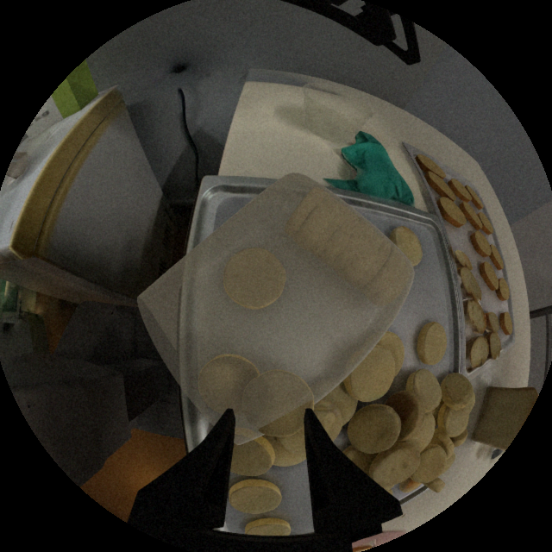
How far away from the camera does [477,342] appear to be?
18.2 cm

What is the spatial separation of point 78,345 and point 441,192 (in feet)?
3.252

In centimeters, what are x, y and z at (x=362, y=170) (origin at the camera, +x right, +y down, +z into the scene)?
(11.8, -14.4, 22.8)

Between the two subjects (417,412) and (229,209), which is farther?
(229,209)

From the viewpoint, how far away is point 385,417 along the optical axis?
126mm

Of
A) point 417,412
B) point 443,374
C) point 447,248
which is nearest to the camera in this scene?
point 417,412

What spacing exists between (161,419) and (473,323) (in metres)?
0.913

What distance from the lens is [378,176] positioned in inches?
8.62

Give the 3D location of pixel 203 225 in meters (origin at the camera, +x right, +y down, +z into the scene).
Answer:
(-0.069, -0.048, 0.178)

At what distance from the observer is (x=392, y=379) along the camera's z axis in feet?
0.471

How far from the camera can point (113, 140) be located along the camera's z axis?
1.132 ft

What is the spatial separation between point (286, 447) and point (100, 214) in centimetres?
63.5

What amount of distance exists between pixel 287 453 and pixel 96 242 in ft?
1.981

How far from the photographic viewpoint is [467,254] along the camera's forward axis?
246 mm

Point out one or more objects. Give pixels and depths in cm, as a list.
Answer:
- bread round (297, 418): 11.4 cm
- baguette slice (478, 348): 18.1 cm
- translucent plastic bag (323, 276): 12.8 cm

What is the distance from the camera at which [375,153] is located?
22.7 cm

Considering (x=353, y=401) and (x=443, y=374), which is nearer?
(x=353, y=401)

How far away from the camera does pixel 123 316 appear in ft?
1.728
